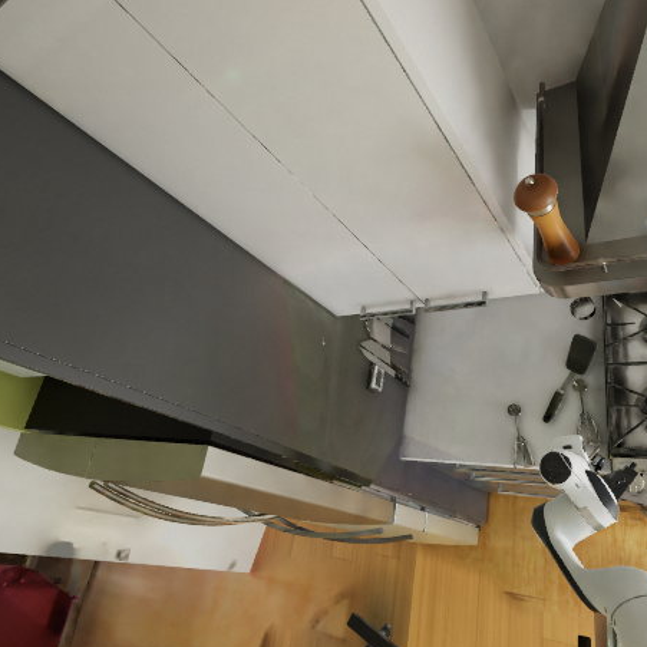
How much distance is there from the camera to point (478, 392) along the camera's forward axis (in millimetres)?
1770

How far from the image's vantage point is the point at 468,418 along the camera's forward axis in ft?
5.756

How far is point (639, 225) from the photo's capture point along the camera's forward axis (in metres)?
0.845

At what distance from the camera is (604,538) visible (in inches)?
84.48

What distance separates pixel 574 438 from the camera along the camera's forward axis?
4.053 ft

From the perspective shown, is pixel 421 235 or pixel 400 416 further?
pixel 400 416

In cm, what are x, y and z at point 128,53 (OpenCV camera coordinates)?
(-29.7, -41.1, 79.8)

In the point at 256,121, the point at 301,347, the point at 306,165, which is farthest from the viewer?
the point at 301,347

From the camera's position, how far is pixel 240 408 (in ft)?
4.120

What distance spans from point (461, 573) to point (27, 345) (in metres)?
2.221

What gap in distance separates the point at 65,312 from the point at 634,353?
1.543 meters

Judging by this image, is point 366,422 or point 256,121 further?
point 366,422

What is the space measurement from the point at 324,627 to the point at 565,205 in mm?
2542

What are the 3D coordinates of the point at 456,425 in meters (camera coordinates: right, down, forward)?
(0.456, 0.348, 1.768)

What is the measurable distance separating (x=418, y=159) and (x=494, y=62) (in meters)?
0.318

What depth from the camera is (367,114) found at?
821 mm

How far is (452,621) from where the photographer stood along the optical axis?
2361mm
